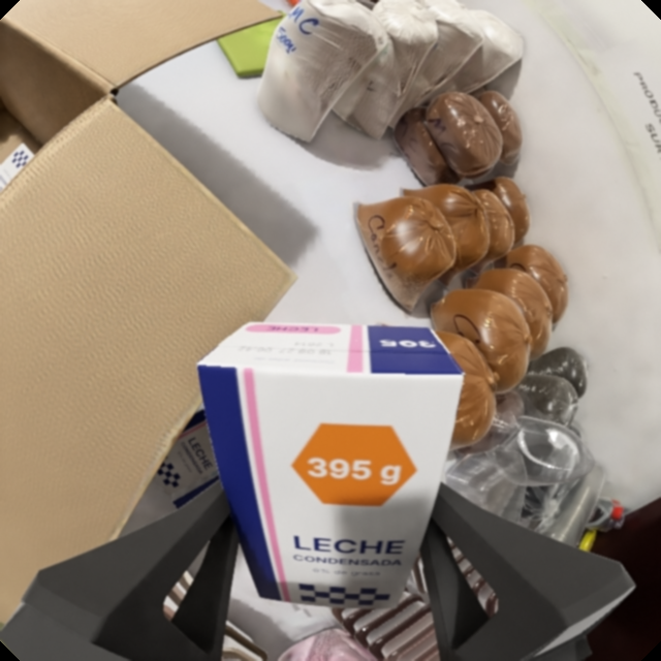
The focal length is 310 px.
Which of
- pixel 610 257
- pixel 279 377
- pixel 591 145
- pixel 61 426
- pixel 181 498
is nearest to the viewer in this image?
pixel 279 377

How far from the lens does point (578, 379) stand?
0.468 m

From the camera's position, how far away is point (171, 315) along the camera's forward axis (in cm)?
11.8

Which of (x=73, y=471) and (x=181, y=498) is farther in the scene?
(x=181, y=498)

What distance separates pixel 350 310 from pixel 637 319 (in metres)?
0.529

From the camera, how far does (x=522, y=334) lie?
36.1 centimetres

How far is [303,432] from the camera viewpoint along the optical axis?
0.231ft

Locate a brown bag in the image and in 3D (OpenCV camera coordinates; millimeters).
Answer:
(449, 111), at (168, -309, 342)

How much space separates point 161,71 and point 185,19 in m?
0.302

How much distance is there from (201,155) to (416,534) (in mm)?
415

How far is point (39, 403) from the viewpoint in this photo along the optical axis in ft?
0.281

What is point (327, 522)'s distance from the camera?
79mm

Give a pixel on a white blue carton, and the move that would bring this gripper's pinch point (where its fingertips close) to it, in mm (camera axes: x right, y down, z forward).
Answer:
(331,453), offset (1, -24, -27)

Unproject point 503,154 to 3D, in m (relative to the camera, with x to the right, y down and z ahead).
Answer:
(0.293, -0.298, 0.415)

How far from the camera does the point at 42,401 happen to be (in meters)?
0.086

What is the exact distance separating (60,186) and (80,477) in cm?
12.4

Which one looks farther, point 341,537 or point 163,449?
point 163,449

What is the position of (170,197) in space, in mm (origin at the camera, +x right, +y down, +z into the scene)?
(-69, -58, 115)

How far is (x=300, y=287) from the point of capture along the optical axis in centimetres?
36.9
